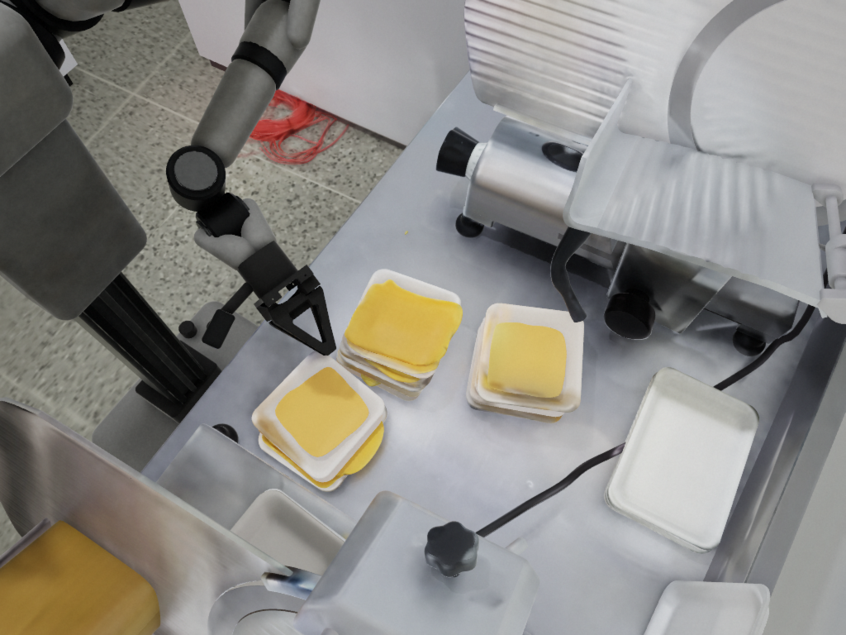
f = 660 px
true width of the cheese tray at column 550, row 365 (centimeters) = 12.7
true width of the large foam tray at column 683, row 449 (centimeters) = 14.0
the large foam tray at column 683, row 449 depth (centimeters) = 85.1
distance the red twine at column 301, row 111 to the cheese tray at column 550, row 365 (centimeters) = 164.8
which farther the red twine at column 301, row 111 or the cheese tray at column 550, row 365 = red twine
